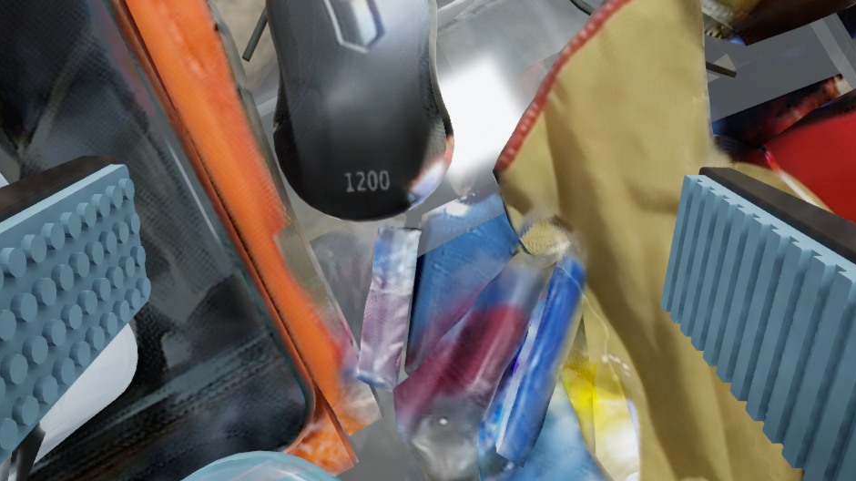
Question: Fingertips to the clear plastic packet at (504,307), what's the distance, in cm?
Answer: 12 centimetres

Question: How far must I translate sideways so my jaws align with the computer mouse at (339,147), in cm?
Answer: 3 centimetres left

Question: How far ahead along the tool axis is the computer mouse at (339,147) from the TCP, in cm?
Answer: 13 centimetres

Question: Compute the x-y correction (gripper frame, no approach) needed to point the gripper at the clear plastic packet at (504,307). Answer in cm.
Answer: 3 centimetres right; 6 centimetres down

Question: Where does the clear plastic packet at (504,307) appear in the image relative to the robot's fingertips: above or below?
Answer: below

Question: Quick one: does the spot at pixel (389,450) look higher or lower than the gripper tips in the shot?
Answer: lower

